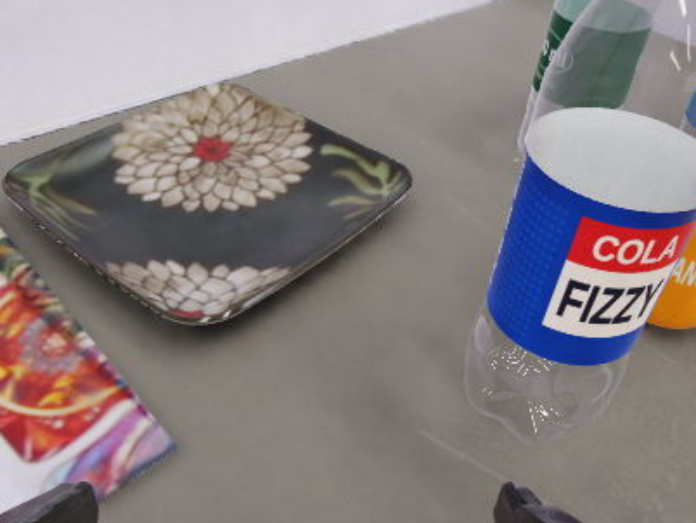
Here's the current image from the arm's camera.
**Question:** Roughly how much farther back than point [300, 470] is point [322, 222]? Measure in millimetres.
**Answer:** approx. 117mm

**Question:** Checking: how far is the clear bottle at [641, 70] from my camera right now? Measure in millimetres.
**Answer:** approx. 193mm

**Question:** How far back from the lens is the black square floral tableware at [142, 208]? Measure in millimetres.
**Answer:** approx. 420mm

